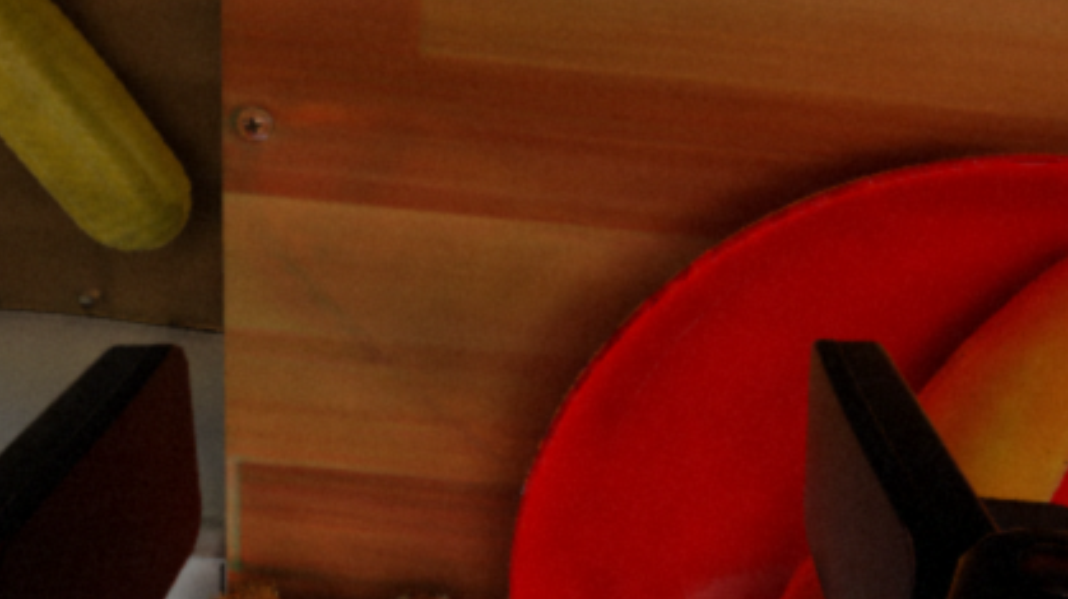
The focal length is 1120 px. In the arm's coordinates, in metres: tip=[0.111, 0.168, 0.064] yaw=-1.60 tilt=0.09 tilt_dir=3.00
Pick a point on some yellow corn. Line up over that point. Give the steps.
Yellow corn: pixel (128, 169)
Spot straight below the gripper: (555, 137)
Gap right in the picture: about -0.113 m
Gap up in the picture: about -0.029 m
Picture right, in the arm's axes = (cos(yaw), sin(yaw)) = (cos(-1.60), sin(-1.60)) = (-0.029, -1.000)
Picture up, in the arm's axes = (-sin(yaw), cos(yaw)) = (1.000, -0.029)
Move = gap right * picture right + gap up * picture up = -0.113 * (-0.029, -1.000) + (-0.029) * (1.000, -0.029) = (-0.026, 0.114) m
Target = tip + move = (0.111, 0.168) + (-0.026, 0.114) = (0.085, 0.282) m
Distance to move = sqrt((-0.026)^2 + 0.114^2) = 0.117 m
Lined up to begin with (within 0.02 m)? 0.117 >= 0.02, so no
